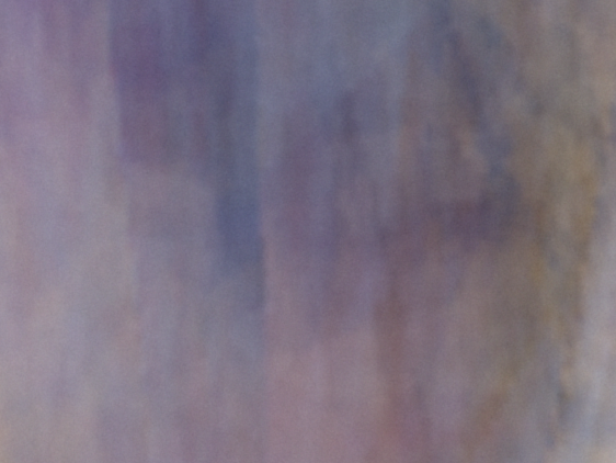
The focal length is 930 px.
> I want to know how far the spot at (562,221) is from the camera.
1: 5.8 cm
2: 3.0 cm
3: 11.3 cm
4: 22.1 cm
2
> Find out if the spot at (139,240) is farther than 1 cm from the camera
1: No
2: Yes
2
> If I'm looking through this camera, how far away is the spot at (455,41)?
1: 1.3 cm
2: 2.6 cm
2
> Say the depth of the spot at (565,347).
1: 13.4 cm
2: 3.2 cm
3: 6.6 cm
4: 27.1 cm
2
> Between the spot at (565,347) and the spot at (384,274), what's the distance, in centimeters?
0.8 cm
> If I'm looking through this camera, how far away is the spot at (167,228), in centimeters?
2.9 cm
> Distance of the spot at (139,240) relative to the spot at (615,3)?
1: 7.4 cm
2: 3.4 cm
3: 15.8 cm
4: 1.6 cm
4
